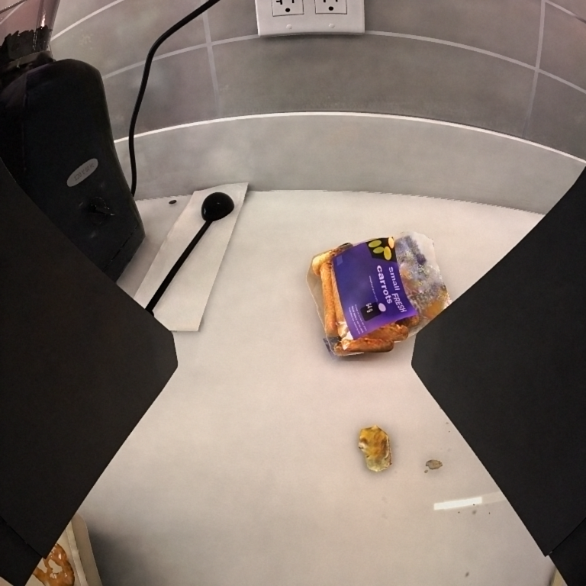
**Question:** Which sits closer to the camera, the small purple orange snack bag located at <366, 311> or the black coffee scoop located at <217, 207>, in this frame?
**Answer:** the small purple orange snack bag

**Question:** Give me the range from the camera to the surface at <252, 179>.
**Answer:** approx. 14.6 inches

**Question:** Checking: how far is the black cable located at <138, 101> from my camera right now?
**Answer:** approx. 9.5 inches

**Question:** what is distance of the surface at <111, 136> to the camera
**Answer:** approx. 9.1 inches

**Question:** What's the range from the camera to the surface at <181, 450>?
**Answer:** approx. 6.3 inches

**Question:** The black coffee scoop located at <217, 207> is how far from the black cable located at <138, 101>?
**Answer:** approx. 6.3 inches

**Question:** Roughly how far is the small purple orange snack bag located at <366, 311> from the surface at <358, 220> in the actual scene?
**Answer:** approx. 6.6 inches

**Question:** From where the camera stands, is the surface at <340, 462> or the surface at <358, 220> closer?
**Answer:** the surface at <340, 462>

